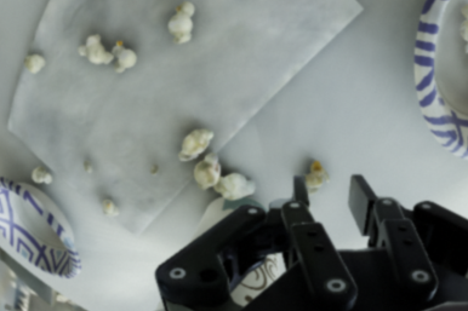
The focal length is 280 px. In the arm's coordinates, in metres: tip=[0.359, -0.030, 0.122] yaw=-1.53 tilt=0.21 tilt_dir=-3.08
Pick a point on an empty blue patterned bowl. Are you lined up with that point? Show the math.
Empty blue patterned bowl: at (39, 217)
Going straight down, the gripper lands at: (319, 156)
Offset right in the picture: about -0.318 m
Offset up in the picture: about -0.096 m
Picture right, in the arm's axes = (cos(yaw), sin(yaw)) = (cos(-1.53), sin(-1.53)) = (0.041, -0.999)
Picture up, in the arm's axes = (-sin(yaw), cos(yaw)) = (0.999, 0.041)
Move = offset right * picture right + offset up * picture up = -0.318 * (0.041, -0.999) + (-0.096) * (0.999, 0.041) = (-0.109, 0.314) m
New position = tip + move = (0.359, -0.030) + (-0.109, 0.314) = (0.250, 0.284) m
Length of the move = sqrt((-0.109)^2 + 0.314^2) = 0.332 m
Lined up (within 0.02 m)? 0.332 >= 0.02, so no
